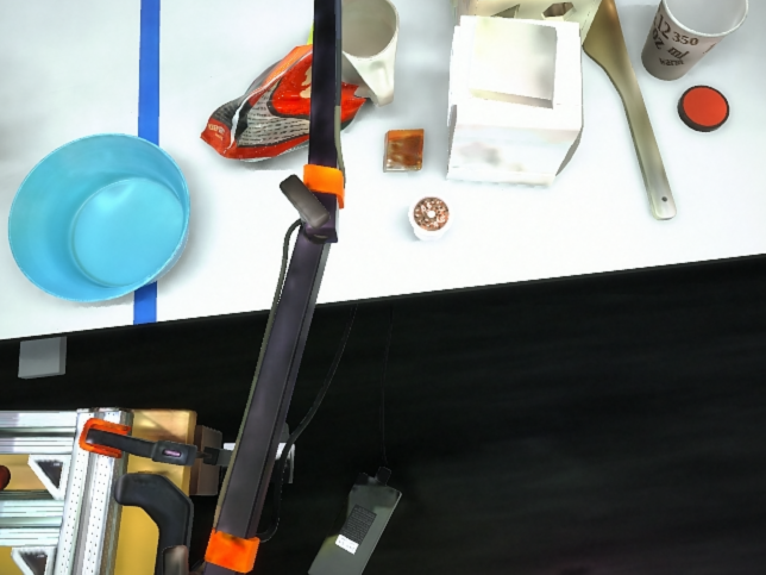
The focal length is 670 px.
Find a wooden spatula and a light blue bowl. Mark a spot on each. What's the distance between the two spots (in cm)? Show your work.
Wooden spatula: pixel (600, 33), depth ≈ 79.6 cm
Light blue bowl: pixel (83, 247), depth ≈ 70.7 cm
Difference across the image ≈ 62.7 cm
Depth difference = 79.6 - 70.7 = 8.9 cm
Total distance = √(difference across the image² + depth difference²) = √(62.7² + 8.9²) = 63.3 cm
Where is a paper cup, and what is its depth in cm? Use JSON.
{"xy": [671, 41], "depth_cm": 71.0}
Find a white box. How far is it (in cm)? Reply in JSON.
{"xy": [539, 143], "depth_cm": 64.5}
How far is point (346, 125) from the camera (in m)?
0.741
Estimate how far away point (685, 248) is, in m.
0.716
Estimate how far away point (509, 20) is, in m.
0.622
